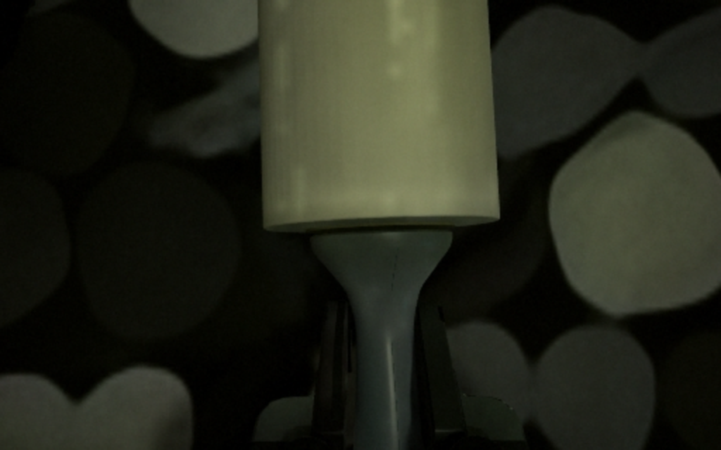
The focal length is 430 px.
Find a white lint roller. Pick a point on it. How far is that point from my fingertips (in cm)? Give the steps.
Where the fingertips would meet: pixel (381, 323), depth ≈ 12.3 cm
White lint roller: pixel (413, 94), depth ≈ 8.9 cm
Forward = object depth − fingertip depth = 8.9 − 12.3 = -3.4 cm
Right of the fingertips ≈ 0.5 cm
Down from the fingertips ≈ -5.5 cm
Straight-line distance = √(forward² + right² + down²) = √((-3.4)² + 0.5² + (-5.5)²) = 6.5 cm
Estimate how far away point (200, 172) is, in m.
0.191
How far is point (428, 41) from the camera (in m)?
0.091
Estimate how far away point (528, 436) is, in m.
0.176
